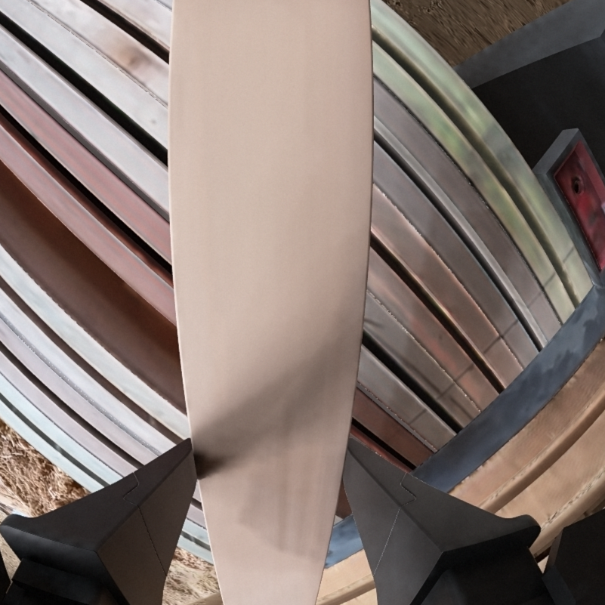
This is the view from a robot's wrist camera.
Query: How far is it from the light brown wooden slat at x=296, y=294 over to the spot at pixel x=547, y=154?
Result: ~6.7 inches
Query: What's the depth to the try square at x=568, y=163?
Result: ~6.1 inches
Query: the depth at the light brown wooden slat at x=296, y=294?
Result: ~3.9 inches
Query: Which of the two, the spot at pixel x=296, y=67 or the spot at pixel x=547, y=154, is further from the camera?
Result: the spot at pixel x=547, y=154
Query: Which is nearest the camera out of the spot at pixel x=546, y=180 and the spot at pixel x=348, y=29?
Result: the spot at pixel x=348, y=29
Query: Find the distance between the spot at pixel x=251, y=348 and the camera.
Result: ~4.0 inches
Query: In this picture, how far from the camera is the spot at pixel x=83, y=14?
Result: ~4.6 inches
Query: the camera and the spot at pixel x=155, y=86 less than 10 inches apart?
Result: yes
